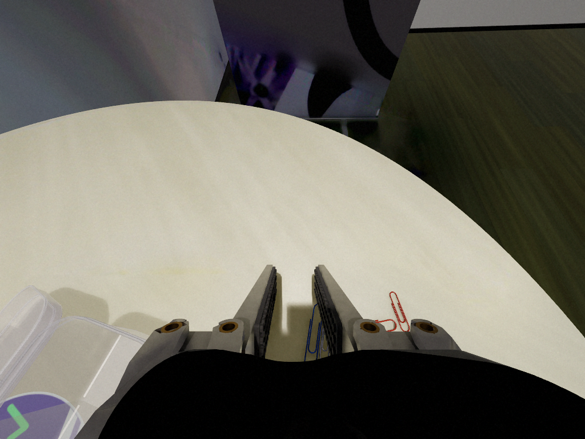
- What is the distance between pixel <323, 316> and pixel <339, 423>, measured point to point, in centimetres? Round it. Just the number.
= 9
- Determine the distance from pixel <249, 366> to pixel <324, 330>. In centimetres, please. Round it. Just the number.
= 10
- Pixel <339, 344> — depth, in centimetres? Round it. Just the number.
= 8
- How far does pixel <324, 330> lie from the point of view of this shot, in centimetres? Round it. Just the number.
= 10
